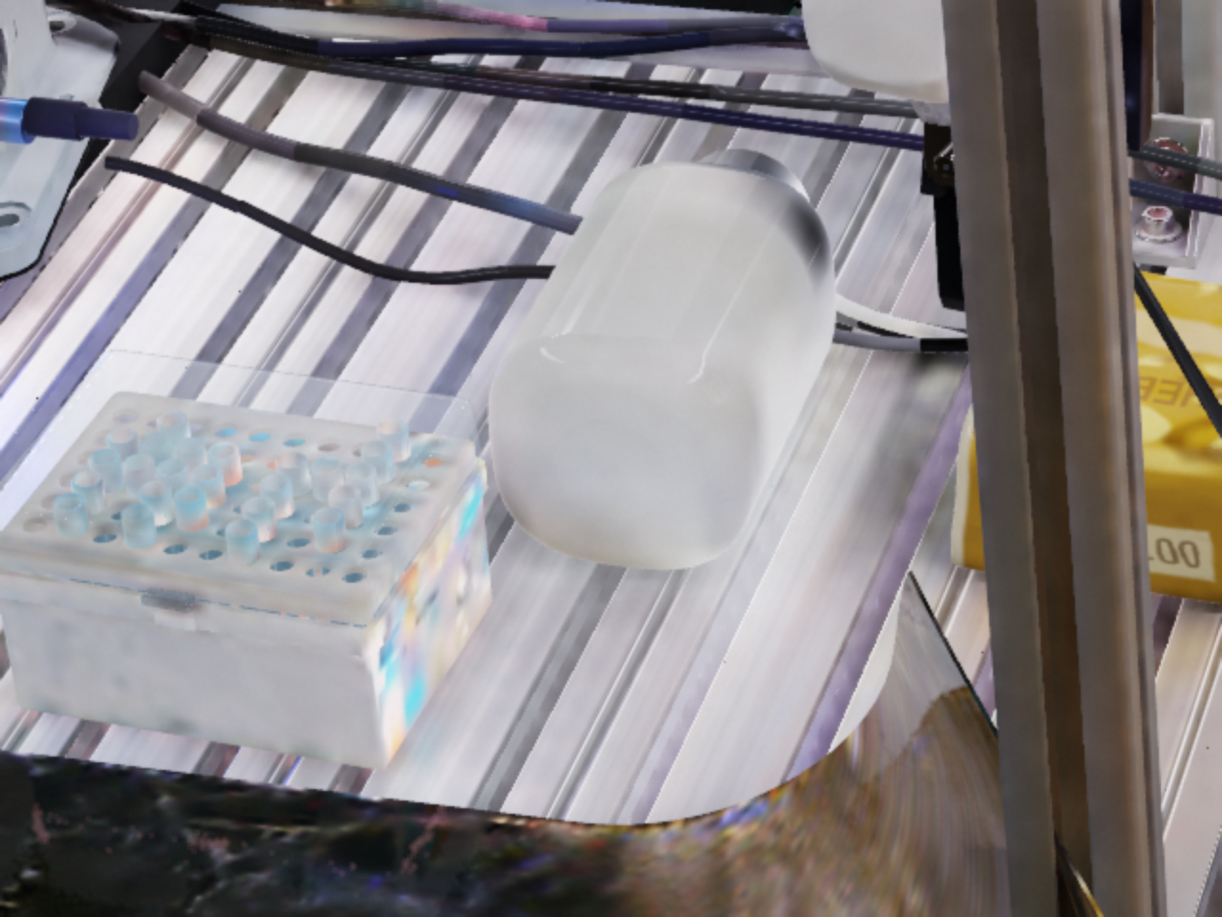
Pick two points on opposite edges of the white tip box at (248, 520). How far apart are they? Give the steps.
True span ≈ 10.7 cm
Edges: (218, 742), (270, 370)
Span in pixels = √((270 - 218)² + (742 - 370)²) = 376 px
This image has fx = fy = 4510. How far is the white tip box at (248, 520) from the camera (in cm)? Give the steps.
Distance = focal length × true span / span in pixels = 4510 × 10.7 / 376 = 128.3 cm
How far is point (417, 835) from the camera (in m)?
1.206
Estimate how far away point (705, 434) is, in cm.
126.1
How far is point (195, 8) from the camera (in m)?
1.586
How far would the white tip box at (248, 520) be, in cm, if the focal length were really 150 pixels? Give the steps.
Distance = focal length × true span / span in pixels = 150 × 10.7 / 376 = 4.3 cm
